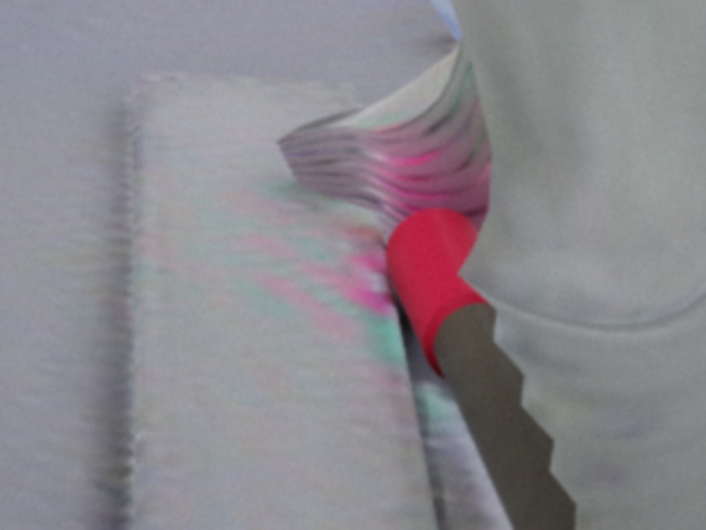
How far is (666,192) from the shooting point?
0.325m

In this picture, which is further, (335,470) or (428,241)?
(428,241)

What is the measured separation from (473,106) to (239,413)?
0.064m

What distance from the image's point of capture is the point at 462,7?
1.127 feet

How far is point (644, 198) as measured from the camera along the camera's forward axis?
32.6 centimetres

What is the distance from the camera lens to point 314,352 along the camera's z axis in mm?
417

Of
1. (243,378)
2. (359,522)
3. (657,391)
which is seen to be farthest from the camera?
(243,378)

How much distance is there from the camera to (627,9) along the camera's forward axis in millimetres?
338

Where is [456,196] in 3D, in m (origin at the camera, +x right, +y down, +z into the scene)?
(0.015, -0.010, 0.445)

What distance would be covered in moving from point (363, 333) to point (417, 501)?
47mm

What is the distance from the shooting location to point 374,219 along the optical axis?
0.460m

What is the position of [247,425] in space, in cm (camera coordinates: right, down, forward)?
(-1.3, 2.0, 39.5)

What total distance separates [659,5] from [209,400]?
0.094 m

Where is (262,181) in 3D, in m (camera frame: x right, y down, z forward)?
(-0.013, -0.012, 0.470)

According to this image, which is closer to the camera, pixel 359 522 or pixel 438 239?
pixel 359 522

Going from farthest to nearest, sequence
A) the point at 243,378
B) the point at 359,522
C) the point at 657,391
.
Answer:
the point at 243,378
the point at 359,522
the point at 657,391

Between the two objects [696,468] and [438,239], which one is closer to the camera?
[696,468]

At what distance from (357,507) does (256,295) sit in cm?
6.1

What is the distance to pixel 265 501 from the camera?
0.377 m

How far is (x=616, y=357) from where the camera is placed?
31.3 cm

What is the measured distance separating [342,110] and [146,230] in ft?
0.201

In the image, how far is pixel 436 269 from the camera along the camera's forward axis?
42.4 centimetres
